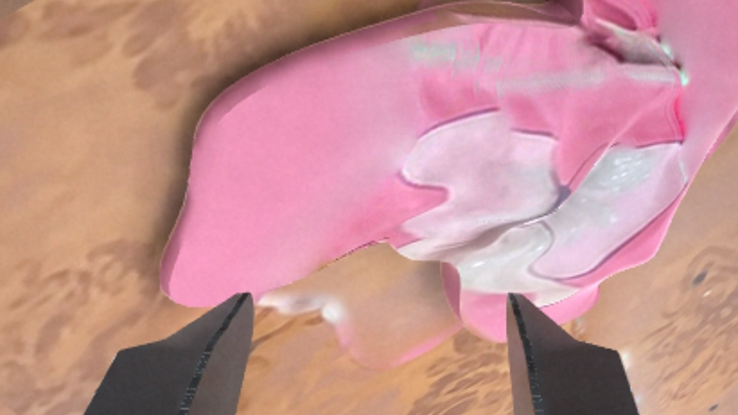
1. Say the depth of the pink cloth at <451, 96>.
35.6 cm
2. For this photo, is the spot at <665, 406> or the spot at <245, 60> closer to the camera?
The spot at <245, 60>
3. For this image, is the camera closer to the spot at <379, 273> or not, when compared with the spot at <196, 194>?
No
